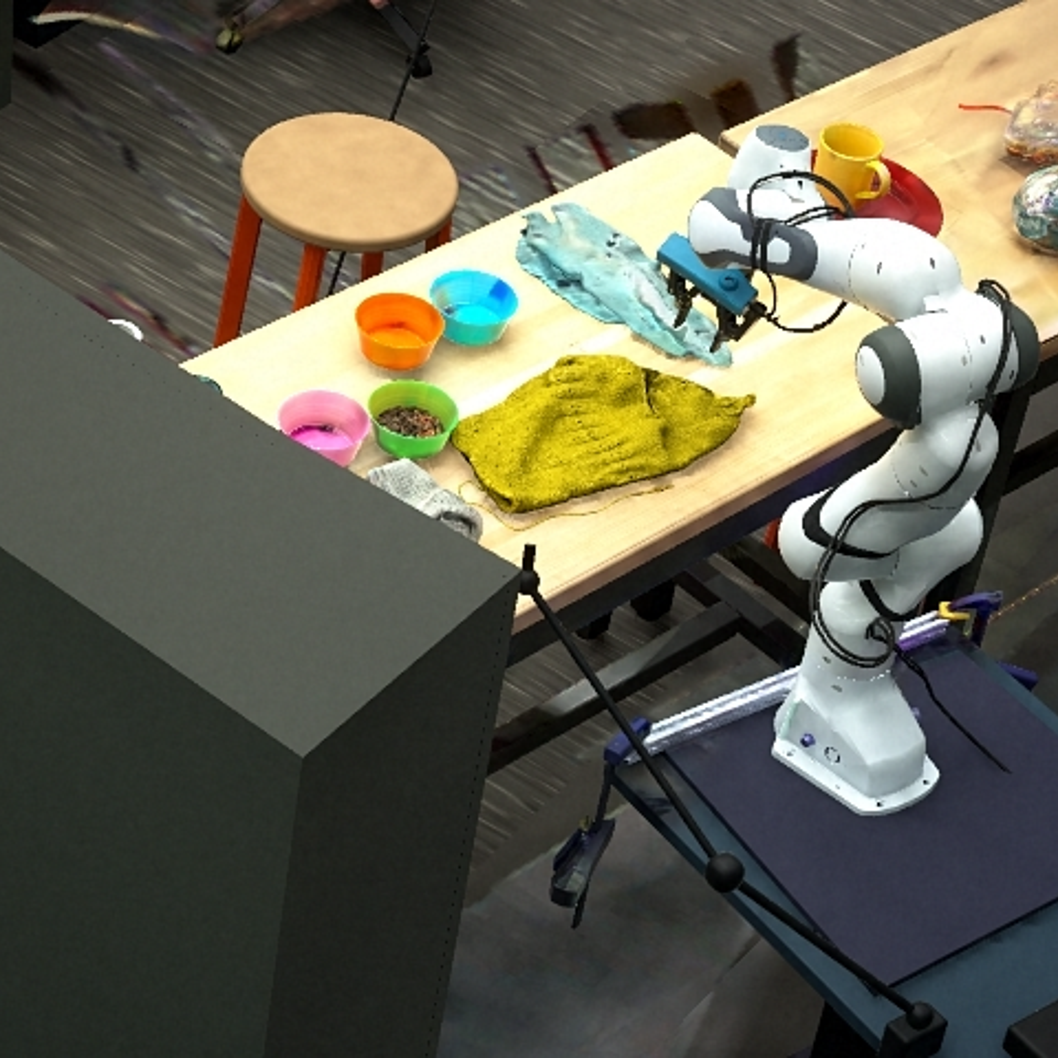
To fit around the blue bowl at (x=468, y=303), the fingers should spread 0.11 m.
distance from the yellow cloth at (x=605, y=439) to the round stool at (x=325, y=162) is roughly 1.10 m
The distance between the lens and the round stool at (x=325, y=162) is 5.62 m.
